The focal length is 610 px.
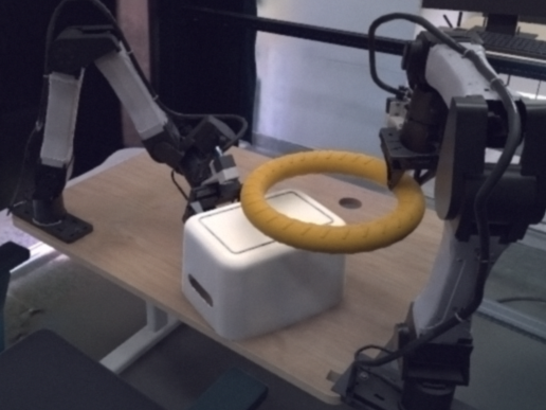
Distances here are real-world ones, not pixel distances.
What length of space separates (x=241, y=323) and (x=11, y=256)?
511 millimetres

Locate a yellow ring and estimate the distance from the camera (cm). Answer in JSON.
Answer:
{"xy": [253, 193], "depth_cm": 96.1}

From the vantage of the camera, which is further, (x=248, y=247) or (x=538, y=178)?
(x=248, y=247)

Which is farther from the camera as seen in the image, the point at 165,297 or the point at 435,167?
the point at 165,297

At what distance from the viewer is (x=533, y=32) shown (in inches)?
93.85

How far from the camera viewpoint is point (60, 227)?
47.82 inches

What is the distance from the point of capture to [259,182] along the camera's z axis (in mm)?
999

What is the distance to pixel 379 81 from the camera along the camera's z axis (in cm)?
98.7

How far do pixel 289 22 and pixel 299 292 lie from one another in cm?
131.6

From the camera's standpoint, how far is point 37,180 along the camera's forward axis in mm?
1161

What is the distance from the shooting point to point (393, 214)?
0.91 metres

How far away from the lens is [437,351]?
0.81 m

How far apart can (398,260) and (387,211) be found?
0.18m

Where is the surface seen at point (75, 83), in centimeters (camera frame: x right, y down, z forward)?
(-35.9, -22.2, 107.4)

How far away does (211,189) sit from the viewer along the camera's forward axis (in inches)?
45.08

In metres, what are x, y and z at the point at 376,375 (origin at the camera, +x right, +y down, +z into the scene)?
(0.142, 0.240, 0.911)

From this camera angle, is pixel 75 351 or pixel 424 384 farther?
pixel 75 351

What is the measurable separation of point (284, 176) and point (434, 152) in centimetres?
25.1
